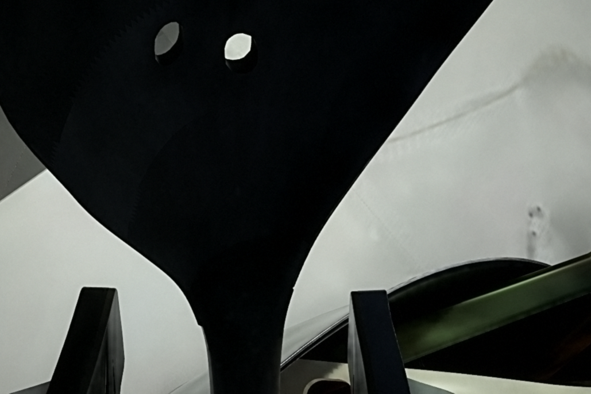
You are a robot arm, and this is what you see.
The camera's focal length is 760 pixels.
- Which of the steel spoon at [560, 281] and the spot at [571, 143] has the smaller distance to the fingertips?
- The steel spoon at [560, 281].
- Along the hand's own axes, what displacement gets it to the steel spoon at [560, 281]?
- 0.099 meters to the right, then 0.041 meters down, then 0.064 meters forward.
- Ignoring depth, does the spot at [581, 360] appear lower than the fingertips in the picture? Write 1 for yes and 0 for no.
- 1.
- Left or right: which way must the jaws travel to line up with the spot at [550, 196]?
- Right.
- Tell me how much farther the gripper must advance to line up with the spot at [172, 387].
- 0.122 meters.
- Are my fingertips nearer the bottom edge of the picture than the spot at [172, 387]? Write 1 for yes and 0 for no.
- 0.
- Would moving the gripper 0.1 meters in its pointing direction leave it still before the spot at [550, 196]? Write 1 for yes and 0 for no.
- 1
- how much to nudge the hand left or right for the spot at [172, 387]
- 0.036 meters to the left.
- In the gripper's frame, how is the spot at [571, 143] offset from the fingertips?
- 0.209 meters to the right, then 0.128 meters down, then 0.324 meters forward.
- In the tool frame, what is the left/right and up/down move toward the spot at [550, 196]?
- 0.185 meters to the right, then 0.145 meters down.
